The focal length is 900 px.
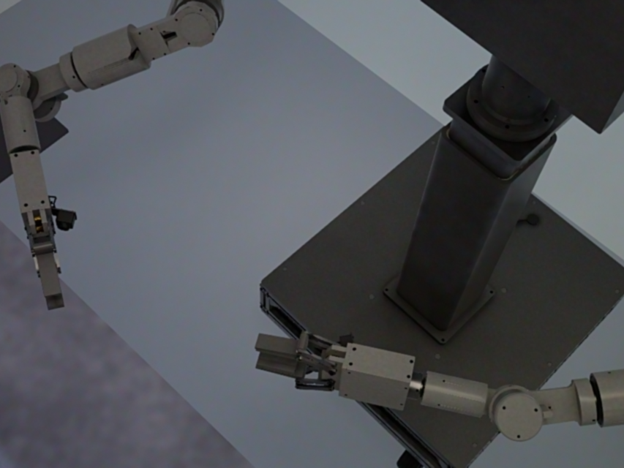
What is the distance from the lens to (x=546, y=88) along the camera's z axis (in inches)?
44.95

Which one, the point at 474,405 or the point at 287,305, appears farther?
the point at 287,305

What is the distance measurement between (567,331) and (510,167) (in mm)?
664

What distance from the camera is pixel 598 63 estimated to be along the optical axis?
1.047 meters

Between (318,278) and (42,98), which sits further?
(318,278)

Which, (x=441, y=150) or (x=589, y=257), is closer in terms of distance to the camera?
(x=441, y=150)

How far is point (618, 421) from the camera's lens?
1.145 meters

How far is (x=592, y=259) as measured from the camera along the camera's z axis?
197.0 cm

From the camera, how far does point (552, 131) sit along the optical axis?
52.04 inches

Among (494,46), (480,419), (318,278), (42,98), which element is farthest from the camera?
(318,278)

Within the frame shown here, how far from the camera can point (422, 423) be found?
177.1 centimetres

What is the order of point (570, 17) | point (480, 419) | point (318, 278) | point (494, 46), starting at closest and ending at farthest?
point (570, 17)
point (494, 46)
point (480, 419)
point (318, 278)

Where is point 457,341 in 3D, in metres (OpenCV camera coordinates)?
(0.303, 0.223, 1.860)

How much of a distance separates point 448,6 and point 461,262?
557mm

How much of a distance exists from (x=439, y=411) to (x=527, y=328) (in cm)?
27.0

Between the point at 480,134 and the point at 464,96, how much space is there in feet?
0.231

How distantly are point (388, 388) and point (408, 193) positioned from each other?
0.881 metres

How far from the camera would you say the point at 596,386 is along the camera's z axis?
3.831ft

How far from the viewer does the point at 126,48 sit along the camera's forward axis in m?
1.333

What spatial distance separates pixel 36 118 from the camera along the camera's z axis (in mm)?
1441

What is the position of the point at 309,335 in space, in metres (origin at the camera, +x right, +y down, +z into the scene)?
(-0.003, 0.137, 1.214)

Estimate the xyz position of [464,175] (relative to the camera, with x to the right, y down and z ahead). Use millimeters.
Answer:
(243, -94, 1421)

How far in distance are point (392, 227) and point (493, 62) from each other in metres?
0.776
